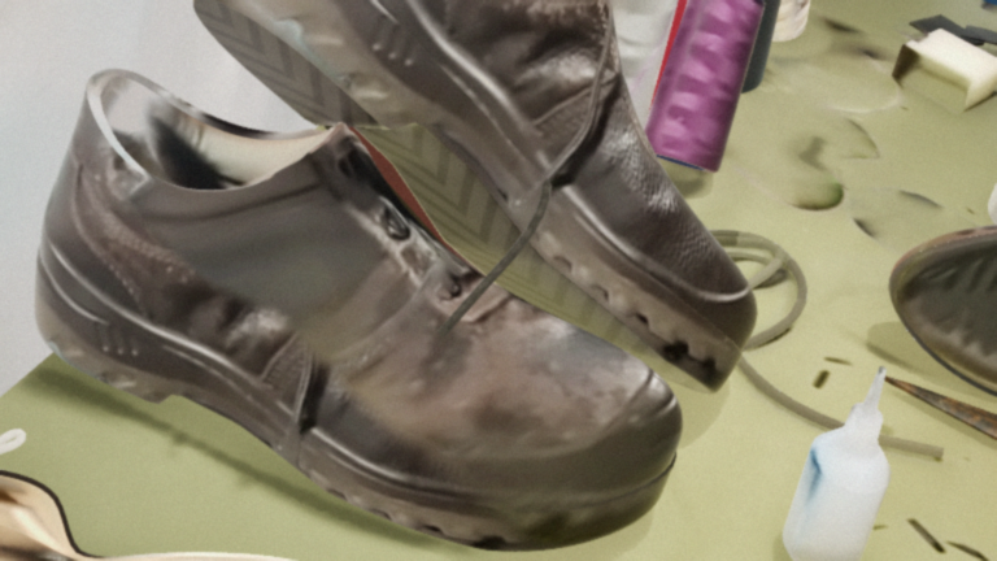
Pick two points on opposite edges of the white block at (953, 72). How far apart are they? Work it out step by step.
Real size: about 7.0 cm
Endpoints: (901, 46), (993, 93)
Size in the image = sqrt((993 - 901)^2 + (93 - 46)^2) = 103 px
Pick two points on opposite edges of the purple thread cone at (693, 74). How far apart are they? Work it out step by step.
Real size: about 4.4 cm
Endpoints: (664, 67), (742, 88)
Size in the image = sqrt((742 - 664)^2 + (88 - 67)^2) = 81 px
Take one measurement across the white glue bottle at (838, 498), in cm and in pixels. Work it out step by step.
Real size: about 3.4 cm
Endpoints: (797, 485), (878, 512)
Size in the image = sqrt((878 - 797)^2 + (512 - 485)^2) = 85 px
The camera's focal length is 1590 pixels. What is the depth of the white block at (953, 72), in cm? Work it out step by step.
Distance = focal length * real size / size in the image = 1590 * 7.0 / 103 = 108.1 cm
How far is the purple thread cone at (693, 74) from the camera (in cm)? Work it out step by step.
Distance = focal length * real size / size in the image = 1590 * 4.4 / 81 = 86.4 cm
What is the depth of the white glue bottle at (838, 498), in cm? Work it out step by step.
Distance = focal length * real size / size in the image = 1590 * 3.4 / 85 = 63.6 cm
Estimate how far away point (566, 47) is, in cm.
64.3
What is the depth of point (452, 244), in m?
0.719
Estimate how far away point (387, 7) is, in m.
0.599
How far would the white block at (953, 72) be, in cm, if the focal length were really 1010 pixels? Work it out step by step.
Distance = focal length * real size / size in the image = 1010 * 7.0 / 103 = 68.6 cm
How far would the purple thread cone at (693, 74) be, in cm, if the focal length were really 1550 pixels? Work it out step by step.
Distance = focal length * real size / size in the image = 1550 * 4.4 / 81 = 84.2 cm
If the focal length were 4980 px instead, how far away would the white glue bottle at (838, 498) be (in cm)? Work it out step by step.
Distance = focal length * real size / size in the image = 4980 * 3.4 / 85 = 199.2 cm
